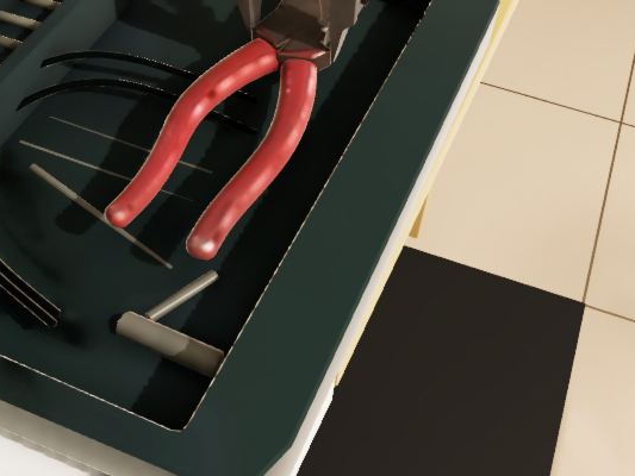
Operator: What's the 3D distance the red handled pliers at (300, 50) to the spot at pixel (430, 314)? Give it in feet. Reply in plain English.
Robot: I'd say 3.4 ft.
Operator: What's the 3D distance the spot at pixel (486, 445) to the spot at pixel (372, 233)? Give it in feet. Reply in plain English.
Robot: I'd say 3.3 ft.
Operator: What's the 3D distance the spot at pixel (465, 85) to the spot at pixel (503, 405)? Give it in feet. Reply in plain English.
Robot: I'd say 3.2 ft.
